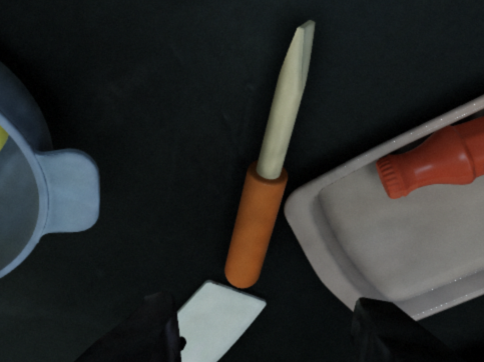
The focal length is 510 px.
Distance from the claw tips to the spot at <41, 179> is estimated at 11.2 centimetres.
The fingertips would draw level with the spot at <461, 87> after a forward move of 15.6 centimetres.
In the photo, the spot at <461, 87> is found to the right of the gripper.
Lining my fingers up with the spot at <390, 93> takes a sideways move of 6.6 centimetres right.
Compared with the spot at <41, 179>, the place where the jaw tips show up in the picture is lower.
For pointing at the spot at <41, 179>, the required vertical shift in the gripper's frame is down.
